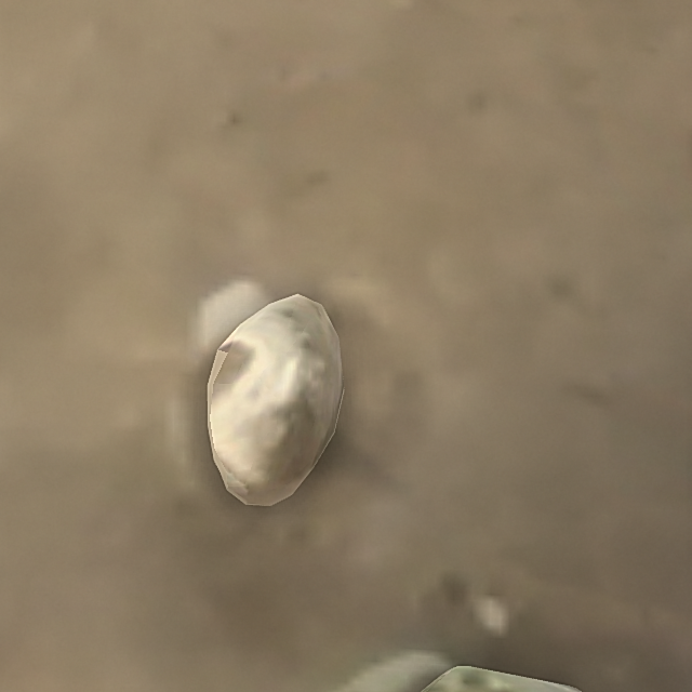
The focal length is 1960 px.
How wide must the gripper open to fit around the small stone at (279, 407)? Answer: roughly 4 centimetres
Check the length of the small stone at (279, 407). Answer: roughly 7 centimetres
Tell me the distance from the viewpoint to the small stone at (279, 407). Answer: roughly 62 centimetres
